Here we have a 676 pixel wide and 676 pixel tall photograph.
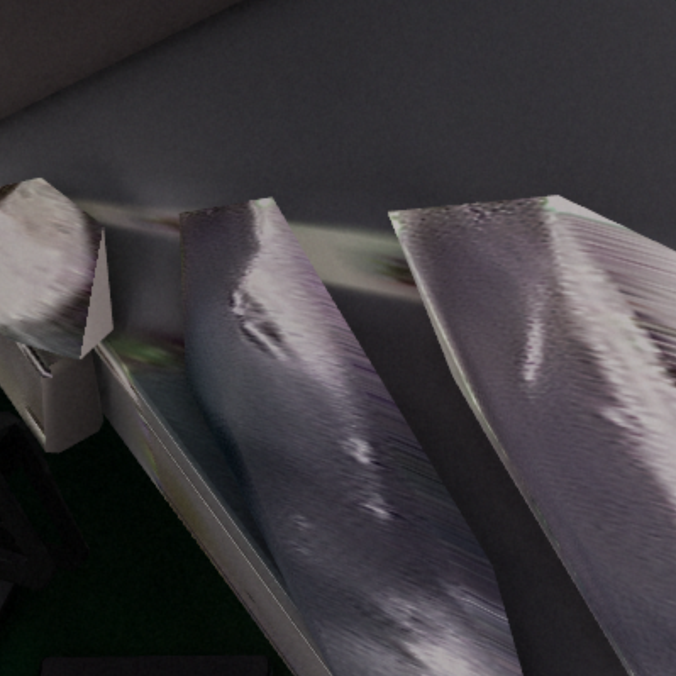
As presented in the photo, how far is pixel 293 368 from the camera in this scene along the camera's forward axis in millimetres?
2146

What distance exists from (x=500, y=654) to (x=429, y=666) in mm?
30

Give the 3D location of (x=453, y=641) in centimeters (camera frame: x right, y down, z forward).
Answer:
(4.7, 12.3, 205.9)

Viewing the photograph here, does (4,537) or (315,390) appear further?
(4,537)

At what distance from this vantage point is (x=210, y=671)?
2.713m

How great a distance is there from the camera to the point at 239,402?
214.6 cm

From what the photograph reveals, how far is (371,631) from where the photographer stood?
2073 mm

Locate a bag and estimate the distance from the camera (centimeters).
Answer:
(361, 571), 208.8 centimeters

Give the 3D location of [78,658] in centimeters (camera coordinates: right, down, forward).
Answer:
(-13.9, 17.2, 272.4)

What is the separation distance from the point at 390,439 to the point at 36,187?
223mm

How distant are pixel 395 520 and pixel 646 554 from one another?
0.114 meters

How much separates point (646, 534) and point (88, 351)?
285 millimetres

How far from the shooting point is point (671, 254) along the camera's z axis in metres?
2.121

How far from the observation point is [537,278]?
2127mm

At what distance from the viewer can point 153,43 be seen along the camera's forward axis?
2300mm

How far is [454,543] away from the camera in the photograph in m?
2.083
